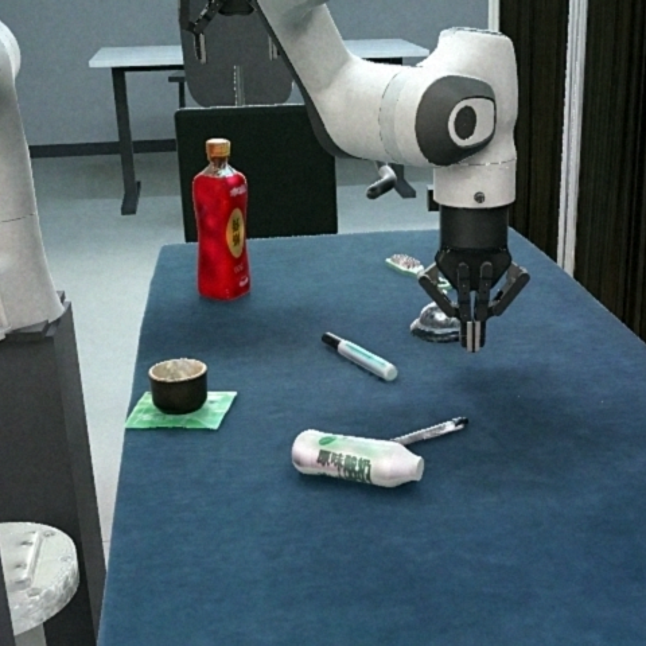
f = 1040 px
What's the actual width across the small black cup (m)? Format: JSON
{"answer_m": 0.056}
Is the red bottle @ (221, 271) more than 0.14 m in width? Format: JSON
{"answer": false}
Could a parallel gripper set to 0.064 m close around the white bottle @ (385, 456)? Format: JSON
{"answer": true}
